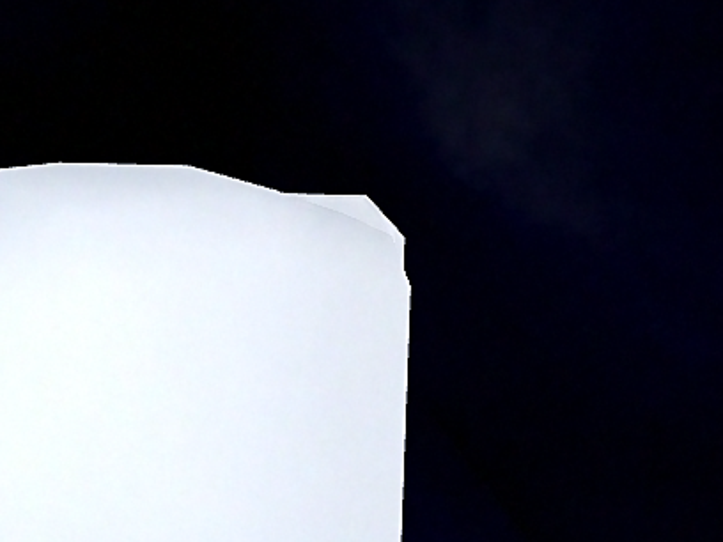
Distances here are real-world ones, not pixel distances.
The segment joining the spot at pixel x=85, y=519 and the spot at pixel x=582, y=108 has a length of 9.4 cm.
The spot at pixel x=254, y=241 and the spot at pixel x=89, y=309 are 3.2 cm apart.
Taking depth into account, the spot at pixel x=110, y=316 and the spot at pixel x=404, y=523 are 20.8 cm apart.
Between the spot at pixel x=85, y=519 and the spot at pixel x=582, y=108, the object deeper in the scene is the spot at pixel x=582, y=108.
The distance from the camera to the spot at pixel x=404, y=523 comes out to 35.5 cm.
Seen from the camera, the spot at pixel x=254, y=241 lies at a depth of 18.2 cm.
Out of the spot at pixel x=606, y=100 and the spot at pixel x=89, y=309, closest to the camera is the spot at pixel x=89, y=309.
